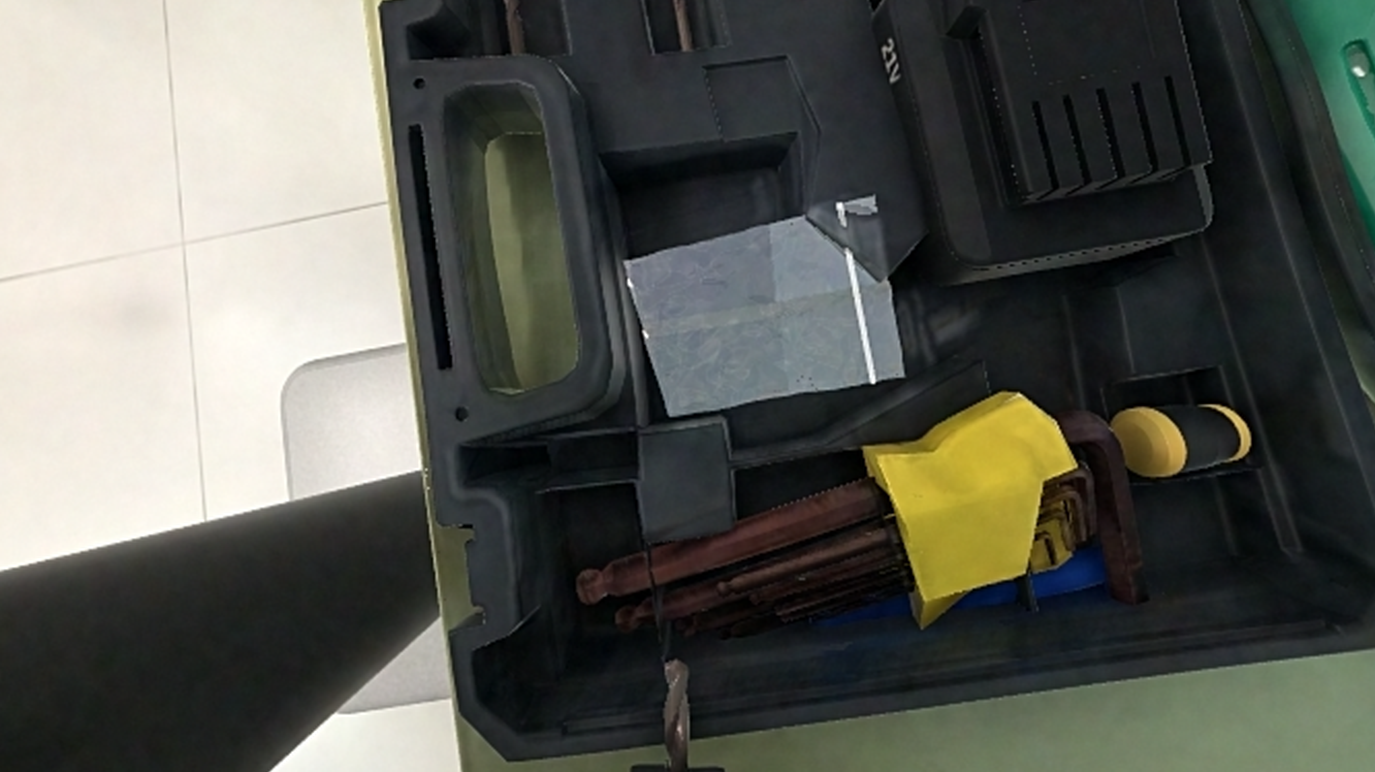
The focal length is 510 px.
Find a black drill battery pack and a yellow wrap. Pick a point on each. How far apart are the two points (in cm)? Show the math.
Black drill battery pack: pixel (1082, 112), depth ≈ 13.5 cm
Yellow wrap: pixel (942, 496), depth ≈ 13.5 cm
Gap in the image plane ≈ 10.8 cm
Depth gap = 13.5 - 13.5 = 0.0 cm
Total distance = √(gap in the image plane² + depth gap²) = √(10.8² + 0.0²) = 10.8 cm
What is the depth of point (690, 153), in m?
0.17
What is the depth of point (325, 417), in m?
0.70
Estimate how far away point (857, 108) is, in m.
0.17
